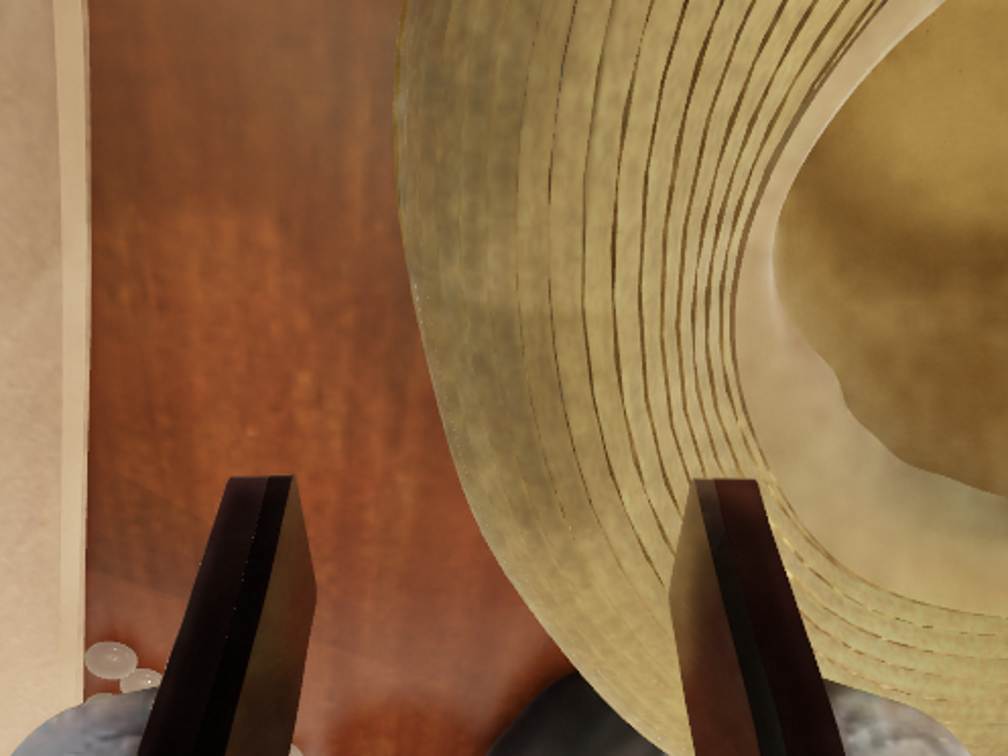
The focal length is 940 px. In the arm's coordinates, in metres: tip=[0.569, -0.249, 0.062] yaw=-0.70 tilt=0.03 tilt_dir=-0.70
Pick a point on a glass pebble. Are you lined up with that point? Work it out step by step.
Glass pebble: at (112, 667)
Spot straight below the gripper: (483, 360)
Error right in the picture: about -0.142 m
Error up in the picture: about -0.232 m
Picture right, in the arm's axes = (cos(yaw), sin(yaw)) = (cos(-0.70), sin(-0.70)) = (0.765, -0.644)
Picture up, in the arm's axes = (-sin(yaw), cos(yaw)) = (0.644, 0.765)
Move = error right * picture right + error up * picture up = -0.142 * (0.765, -0.644) + (-0.232) * (0.644, 0.765) = (-0.258, -0.086) m
Goal = tip + move = (0.569, -0.249) + (-0.258, -0.086) = (0.311, -0.335) m
Length of the move = sqrt((-0.258)^2 + (-0.086)^2) = 0.272 m
Lined up (within 0.02 m)? 0.272 >= 0.02, so no
